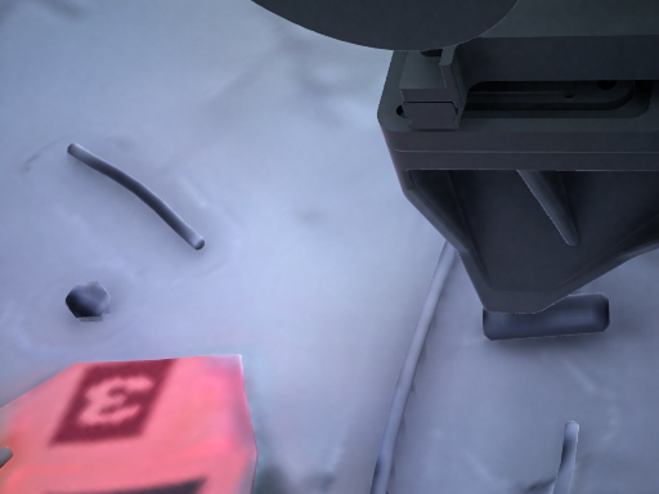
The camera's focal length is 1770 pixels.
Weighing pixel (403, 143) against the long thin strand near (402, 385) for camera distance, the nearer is pixel (403, 143).
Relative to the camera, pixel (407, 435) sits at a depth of 0.385 m.
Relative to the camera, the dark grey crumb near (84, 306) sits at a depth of 0.417 m.
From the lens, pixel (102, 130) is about 0.459 m away.
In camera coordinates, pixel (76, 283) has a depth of 0.422 m.
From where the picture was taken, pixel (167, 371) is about 0.404 m away.
